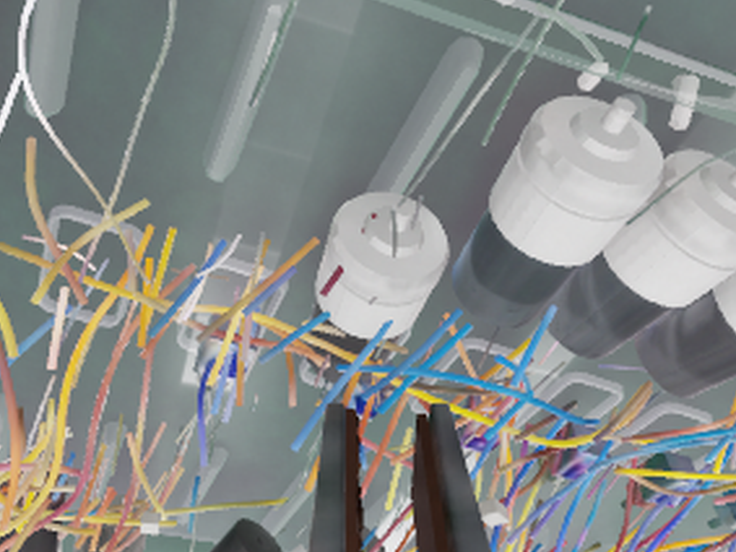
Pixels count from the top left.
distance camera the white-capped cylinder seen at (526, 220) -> 12.4 cm.
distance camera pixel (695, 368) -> 16.6 cm.
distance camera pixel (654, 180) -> 11.5 cm.
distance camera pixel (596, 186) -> 11.2 cm.
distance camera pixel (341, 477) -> 10.8 cm.
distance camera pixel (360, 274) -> 12.9 cm.
